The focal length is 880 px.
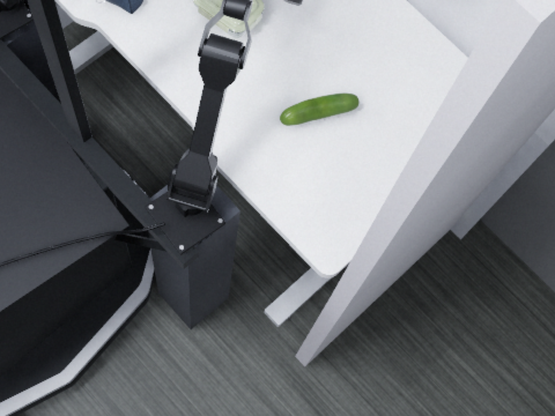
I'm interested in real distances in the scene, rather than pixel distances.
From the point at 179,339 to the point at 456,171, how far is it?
1355 millimetres

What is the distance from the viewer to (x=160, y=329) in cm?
244.5

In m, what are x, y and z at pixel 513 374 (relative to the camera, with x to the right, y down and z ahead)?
(0.673, 0.475, 2.487)

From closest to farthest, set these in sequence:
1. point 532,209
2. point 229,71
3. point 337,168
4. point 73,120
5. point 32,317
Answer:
point 229,71 → point 73,120 → point 337,168 → point 32,317 → point 532,209

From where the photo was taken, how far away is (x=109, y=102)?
2.664m

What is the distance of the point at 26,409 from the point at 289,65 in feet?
3.774

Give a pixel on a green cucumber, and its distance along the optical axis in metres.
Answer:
(315, 111), 1.838 metres

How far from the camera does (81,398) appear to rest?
236.5cm

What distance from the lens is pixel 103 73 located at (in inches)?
106.09

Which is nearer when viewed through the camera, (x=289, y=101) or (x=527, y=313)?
(x=289, y=101)

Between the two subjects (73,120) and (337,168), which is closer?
(73,120)

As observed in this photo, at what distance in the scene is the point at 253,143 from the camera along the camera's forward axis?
1840mm

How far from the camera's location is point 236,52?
1521 mm

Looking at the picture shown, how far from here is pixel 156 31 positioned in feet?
6.265

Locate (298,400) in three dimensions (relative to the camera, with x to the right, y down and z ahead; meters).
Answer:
(0.059, 0.530, 2.412)

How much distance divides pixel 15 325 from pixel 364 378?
3.187 ft

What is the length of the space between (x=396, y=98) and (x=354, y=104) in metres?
0.108

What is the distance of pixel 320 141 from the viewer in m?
1.855
